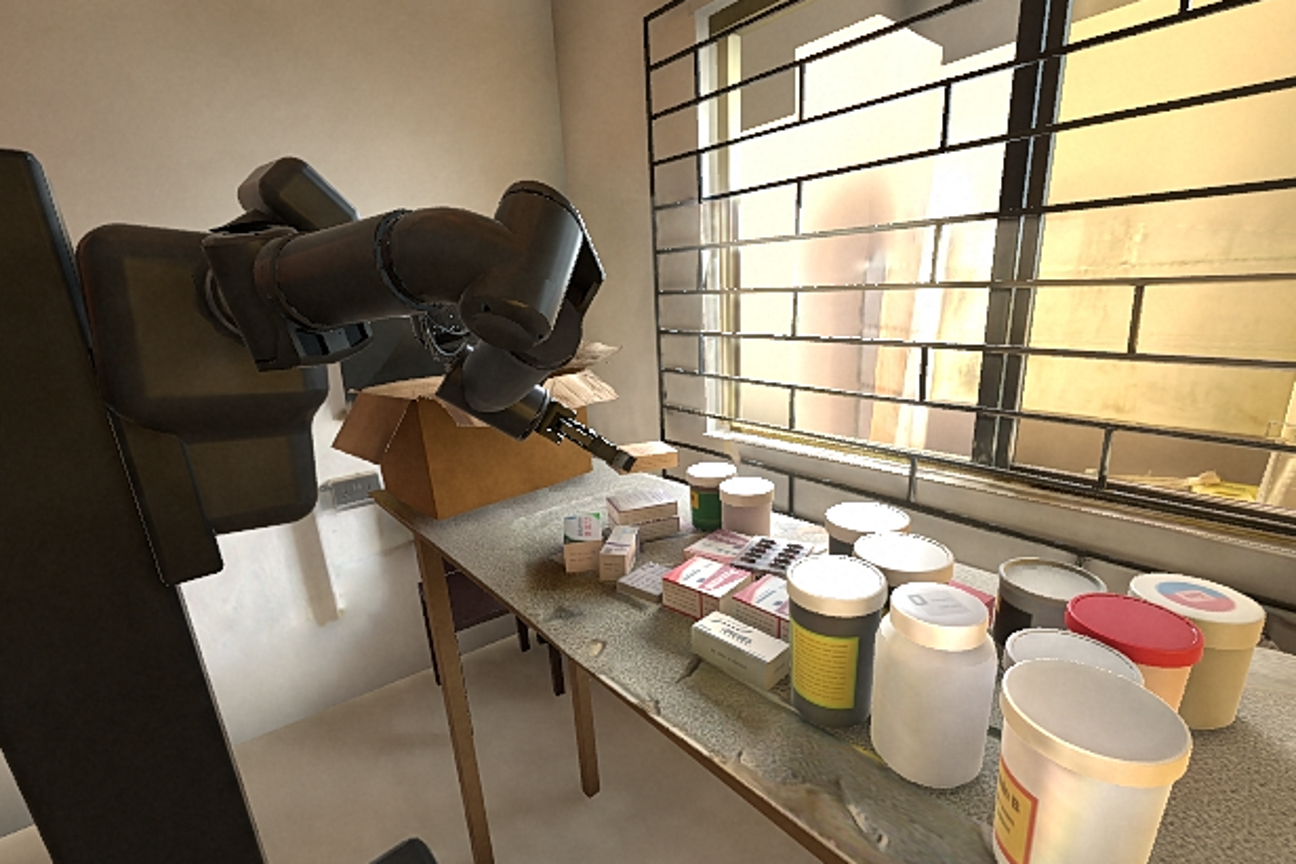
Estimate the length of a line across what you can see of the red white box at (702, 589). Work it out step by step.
True span ~ 9.0 cm
Edges: (663, 577), (731, 598)
Apparent span = sqrt((731 - 663)**2 + (598 - 577)**2) = 71 px
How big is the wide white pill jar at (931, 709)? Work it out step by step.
True span ~ 15.3 cm
Edges: (926, 786), (941, 584)
Apparent span = sqrt((941 - 926)**2 + (786 - 584)**2) = 203 px
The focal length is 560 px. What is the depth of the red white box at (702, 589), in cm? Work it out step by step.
Depth = focal length * true span / apparent span = 560 * 9.0 / 71 = 71.0 cm
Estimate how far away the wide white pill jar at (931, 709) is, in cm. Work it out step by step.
Depth = focal length * true span / apparent span = 560 * 15.3 / 203 = 42.2 cm
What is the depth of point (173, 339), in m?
0.61
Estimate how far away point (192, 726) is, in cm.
73.0
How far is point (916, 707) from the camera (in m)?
0.42
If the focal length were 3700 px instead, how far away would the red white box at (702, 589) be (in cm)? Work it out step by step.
Depth = focal length * true span / apparent span = 3700 * 9.0 / 71 = 469.0 cm
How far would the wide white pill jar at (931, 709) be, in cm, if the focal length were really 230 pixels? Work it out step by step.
Depth = focal length * true span / apparent span = 230 * 15.3 / 203 = 17.3 cm
